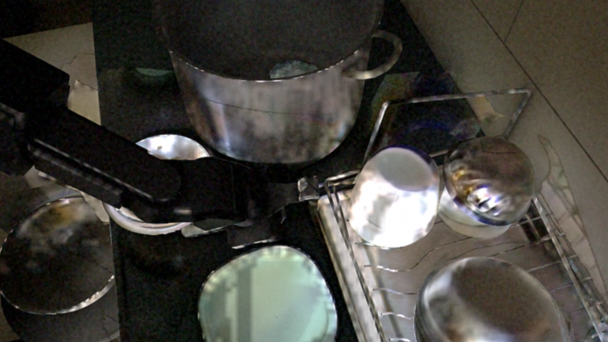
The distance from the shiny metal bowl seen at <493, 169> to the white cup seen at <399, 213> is 13 cm.
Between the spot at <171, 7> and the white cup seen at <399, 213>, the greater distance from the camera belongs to the spot at <171, 7>.
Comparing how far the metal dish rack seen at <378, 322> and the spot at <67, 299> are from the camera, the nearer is the metal dish rack seen at <378, 322>.
